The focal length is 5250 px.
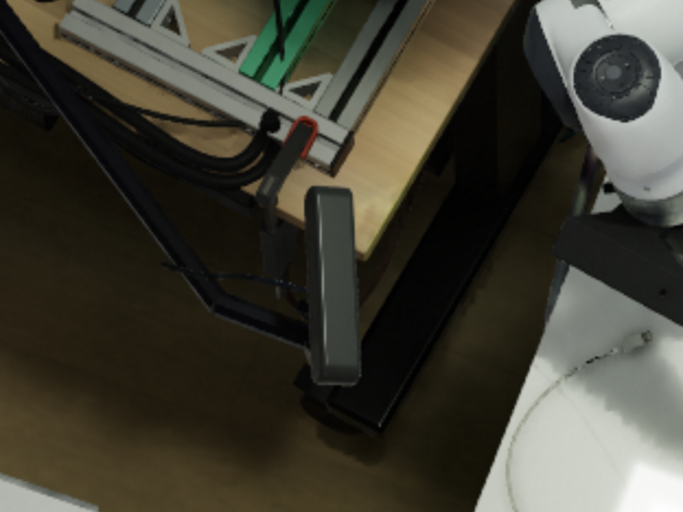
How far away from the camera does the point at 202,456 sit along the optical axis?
532.3 cm

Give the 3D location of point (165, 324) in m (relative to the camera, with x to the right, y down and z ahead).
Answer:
(-0.180, 0.070, 5.366)

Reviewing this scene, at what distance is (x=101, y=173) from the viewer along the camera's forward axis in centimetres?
541.8

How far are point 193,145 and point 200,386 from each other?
726 mm

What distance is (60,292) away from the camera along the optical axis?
211.90 inches

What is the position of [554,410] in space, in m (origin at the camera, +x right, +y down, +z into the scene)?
(0.178, 0.129, 4.373)

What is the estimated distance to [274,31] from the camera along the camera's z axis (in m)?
4.652

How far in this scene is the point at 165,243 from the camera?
13.475ft

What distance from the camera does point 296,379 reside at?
5.259 m

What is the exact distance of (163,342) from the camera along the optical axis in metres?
5.361

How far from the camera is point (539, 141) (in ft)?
17.298

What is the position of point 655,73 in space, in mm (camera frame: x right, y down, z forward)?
(242, -141, 4049)

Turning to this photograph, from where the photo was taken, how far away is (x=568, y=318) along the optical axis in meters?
4.396
